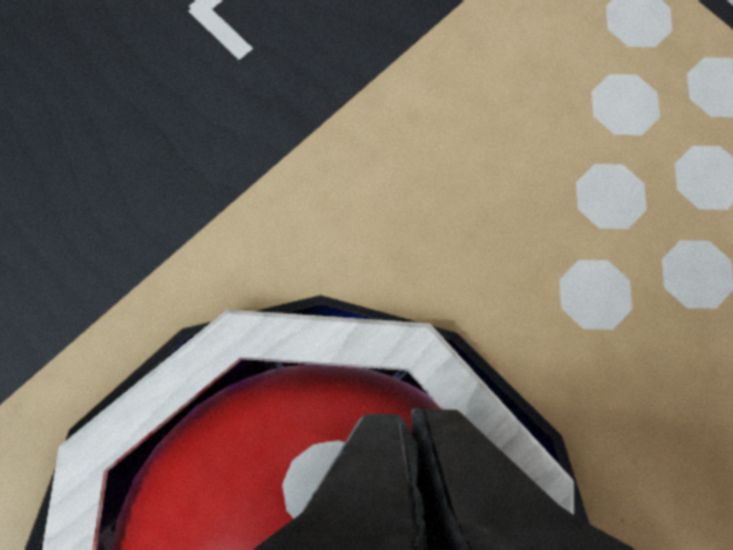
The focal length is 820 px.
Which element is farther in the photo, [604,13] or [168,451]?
[604,13]

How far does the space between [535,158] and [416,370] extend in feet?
0.14

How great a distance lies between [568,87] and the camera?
0.14 meters

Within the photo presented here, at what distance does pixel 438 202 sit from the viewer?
131mm

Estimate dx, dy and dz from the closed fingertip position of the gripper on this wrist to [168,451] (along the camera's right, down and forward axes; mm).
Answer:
(-33, 3, 17)

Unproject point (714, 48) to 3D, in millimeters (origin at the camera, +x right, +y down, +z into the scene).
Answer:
(59, -38, 139)

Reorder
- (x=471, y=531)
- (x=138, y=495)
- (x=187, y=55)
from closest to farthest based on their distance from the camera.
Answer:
(x=471, y=531)
(x=138, y=495)
(x=187, y=55)

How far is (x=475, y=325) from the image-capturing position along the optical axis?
0.12 m

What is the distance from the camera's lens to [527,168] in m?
0.13

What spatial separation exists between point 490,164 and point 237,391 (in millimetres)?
54

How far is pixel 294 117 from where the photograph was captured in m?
0.13

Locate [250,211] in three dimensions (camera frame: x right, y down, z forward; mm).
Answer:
(-18, -10, 130)

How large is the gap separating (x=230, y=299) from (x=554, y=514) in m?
0.07

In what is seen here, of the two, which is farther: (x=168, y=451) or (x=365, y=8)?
(x=365, y=8)

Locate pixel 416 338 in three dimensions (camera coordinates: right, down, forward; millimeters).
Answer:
(7, 9, 118)

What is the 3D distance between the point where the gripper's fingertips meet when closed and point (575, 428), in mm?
33

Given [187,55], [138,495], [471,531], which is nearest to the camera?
[471,531]

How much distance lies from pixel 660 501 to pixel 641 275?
0.111ft

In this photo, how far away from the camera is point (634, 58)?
13.8cm

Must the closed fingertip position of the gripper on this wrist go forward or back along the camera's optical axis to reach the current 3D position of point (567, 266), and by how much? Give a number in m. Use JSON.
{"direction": "forward", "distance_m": 0.028}

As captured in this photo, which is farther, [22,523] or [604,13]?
[604,13]

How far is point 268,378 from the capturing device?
0.12 meters

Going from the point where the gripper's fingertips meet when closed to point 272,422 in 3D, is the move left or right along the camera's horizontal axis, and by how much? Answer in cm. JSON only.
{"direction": "left", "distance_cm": 1.8}

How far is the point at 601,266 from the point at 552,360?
17 millimetres

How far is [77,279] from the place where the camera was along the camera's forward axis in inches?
4.96

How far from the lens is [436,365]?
0.12 metres

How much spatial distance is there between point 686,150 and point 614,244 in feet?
0.07
